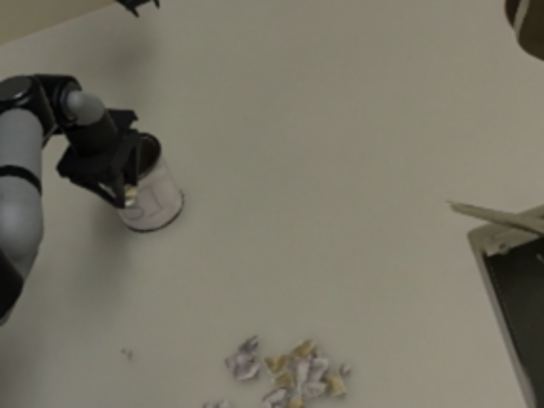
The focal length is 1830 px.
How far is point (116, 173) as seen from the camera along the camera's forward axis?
7.058ft

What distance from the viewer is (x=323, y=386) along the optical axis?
2.081 metres

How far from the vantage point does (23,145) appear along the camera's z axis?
76.01 inches

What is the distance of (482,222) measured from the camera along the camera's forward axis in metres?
2.186

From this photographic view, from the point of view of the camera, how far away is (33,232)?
6.013ft

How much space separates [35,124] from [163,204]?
0.391 meters

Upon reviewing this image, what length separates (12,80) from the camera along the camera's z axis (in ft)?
6.647

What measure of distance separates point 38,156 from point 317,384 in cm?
42.0

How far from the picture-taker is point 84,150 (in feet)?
7.026

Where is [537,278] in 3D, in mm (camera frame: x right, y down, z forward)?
(325, 91, 2233)

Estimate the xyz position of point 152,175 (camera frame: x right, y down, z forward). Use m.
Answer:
(-0.150, -0.036, 2.309)

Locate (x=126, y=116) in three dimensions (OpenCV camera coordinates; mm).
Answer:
(-174, -104, 2177)

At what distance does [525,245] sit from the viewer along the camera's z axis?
227.4 centimetres

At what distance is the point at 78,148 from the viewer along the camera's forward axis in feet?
7.029
